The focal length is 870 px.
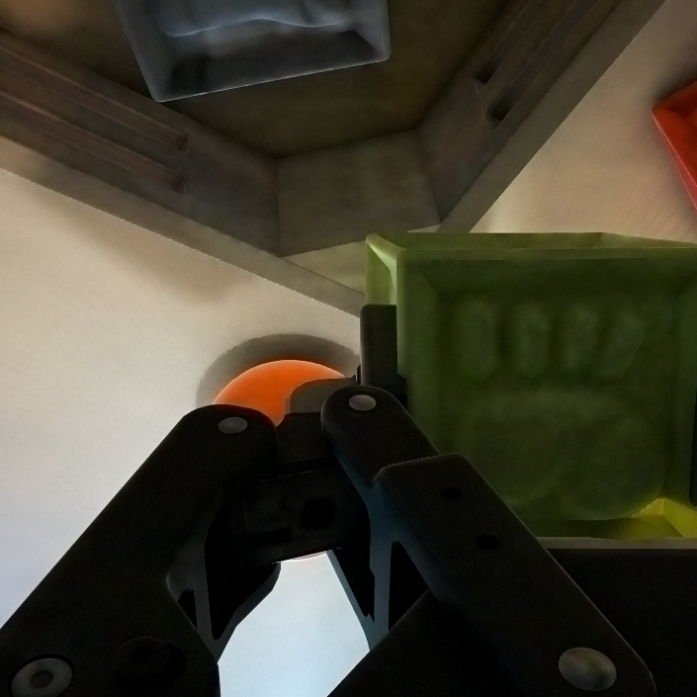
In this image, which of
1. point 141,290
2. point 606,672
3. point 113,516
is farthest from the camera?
point 141,290

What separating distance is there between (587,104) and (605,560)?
0.665 feet

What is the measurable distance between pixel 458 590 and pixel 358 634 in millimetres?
420

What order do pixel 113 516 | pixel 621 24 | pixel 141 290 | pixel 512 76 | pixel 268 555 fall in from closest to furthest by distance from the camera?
pixel 113 516, pixel 268 555, pixel 621 24, pixel 512 76, pixel 141 290

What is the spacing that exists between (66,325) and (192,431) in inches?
8.27

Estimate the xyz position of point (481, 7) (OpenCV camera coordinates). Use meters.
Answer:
(0.037, -0.094, 0.240)

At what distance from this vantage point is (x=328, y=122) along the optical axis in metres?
0.26

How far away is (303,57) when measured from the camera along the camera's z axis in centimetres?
19.0

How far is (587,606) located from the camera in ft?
0.27

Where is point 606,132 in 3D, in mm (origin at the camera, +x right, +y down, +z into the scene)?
(82, -69, 278)

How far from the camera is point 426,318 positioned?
13.9 centimetres

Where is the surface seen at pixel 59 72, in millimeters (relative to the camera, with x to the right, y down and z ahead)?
(-78, -74, 232)

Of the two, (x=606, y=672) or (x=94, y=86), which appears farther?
(x=94, y=86)

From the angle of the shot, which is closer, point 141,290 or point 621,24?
point 621,24

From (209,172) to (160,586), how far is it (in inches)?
6.59

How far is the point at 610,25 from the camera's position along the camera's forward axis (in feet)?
0.64

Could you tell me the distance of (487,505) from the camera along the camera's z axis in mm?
97

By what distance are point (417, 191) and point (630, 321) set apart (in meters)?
0.11

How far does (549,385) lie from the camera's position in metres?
0.14

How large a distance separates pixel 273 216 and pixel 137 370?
115mm

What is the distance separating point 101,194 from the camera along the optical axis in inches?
8.39

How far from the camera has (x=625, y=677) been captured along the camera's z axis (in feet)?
0.25

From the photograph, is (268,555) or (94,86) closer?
(268,555)
